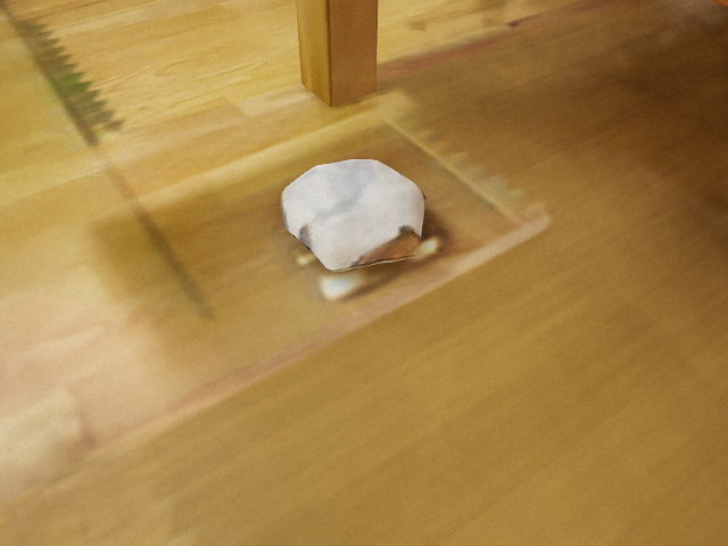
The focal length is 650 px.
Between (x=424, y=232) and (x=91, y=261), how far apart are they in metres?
0.28

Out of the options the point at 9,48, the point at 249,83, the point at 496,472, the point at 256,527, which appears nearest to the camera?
the point at 256,527

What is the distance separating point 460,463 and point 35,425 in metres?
0.28

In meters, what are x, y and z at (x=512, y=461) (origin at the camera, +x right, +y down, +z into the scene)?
(0.093, 0.118, 0.408)

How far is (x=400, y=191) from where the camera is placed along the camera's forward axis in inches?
21.04

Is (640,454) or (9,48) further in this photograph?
(9,48)

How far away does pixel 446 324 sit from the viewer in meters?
0.49

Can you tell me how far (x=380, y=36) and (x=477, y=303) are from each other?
45.0 cm

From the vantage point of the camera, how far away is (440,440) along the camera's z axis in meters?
0.42

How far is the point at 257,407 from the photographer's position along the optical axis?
1.429 ft

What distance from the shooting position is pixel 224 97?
28.07 inches

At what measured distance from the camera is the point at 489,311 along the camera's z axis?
49.6 cm

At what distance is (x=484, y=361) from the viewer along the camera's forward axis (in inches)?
18.23

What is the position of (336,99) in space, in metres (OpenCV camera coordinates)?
(-0.029, -0.183, 0.691)

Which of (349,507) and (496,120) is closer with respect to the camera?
(349,507)

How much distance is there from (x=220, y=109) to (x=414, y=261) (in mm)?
301

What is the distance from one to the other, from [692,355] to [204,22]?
2.276ft

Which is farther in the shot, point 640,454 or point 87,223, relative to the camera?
point 87,223

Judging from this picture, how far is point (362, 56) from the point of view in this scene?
2.218 ft

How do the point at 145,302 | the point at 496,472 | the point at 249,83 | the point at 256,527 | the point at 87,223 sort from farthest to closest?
the point at 249,83 → the point at 87,223 → the point at 145,302 → the point at 496,472 → the point at 256,527

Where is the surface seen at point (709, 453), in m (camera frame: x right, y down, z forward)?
(0.218, 0.114, 0.413)

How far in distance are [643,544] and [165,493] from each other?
0.28 m

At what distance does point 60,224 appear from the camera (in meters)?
0.56
